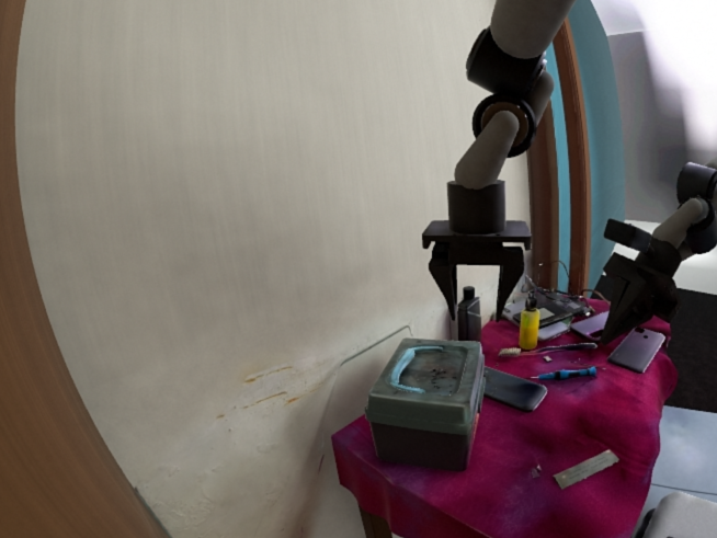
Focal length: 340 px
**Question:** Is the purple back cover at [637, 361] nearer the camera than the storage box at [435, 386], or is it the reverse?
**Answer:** storage box

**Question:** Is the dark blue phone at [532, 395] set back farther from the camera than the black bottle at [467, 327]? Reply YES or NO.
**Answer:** NO

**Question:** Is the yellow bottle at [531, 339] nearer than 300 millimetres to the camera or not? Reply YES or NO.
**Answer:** NO

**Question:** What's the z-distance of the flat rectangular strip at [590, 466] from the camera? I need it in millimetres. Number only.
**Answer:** 286

